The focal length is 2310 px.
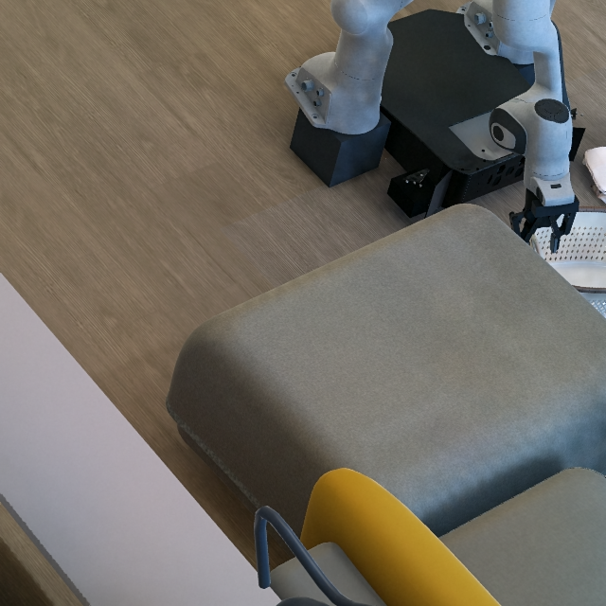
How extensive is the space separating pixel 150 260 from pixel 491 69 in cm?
93.2

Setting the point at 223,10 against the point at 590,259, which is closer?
the point at 590,259

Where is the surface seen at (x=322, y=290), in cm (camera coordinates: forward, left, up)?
(423.9, -3.6, 2.3)

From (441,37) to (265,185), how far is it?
1.838ft

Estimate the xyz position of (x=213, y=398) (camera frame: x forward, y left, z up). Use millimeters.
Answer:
(4151, 161, -171)

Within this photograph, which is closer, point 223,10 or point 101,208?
point 101,208

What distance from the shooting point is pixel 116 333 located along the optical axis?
14.906 feet

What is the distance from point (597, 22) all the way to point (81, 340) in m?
1.692

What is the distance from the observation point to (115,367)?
4482 millimetres

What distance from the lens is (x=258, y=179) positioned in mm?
4922

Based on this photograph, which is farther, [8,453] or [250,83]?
[250,83]

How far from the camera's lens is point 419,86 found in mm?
5002

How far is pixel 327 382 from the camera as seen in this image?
408.6 centimetres

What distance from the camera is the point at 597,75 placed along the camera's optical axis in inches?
211.82

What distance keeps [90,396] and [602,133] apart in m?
1.980

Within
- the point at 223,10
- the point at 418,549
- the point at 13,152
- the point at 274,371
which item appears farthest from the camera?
the point at 223,10

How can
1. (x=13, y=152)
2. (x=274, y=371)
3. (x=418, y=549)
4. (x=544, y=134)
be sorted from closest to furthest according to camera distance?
(x=418, y=549)
(x=274, y=371)
(x=544, y=134)
(x=13, y=152)

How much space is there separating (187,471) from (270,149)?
934mm

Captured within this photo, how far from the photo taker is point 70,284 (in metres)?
4.610

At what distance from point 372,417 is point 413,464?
0.119 metres

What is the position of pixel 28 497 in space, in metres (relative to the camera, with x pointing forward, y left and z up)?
(3.469, 0.412, -0.293)

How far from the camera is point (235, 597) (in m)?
3.414

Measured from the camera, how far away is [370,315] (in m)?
4.218
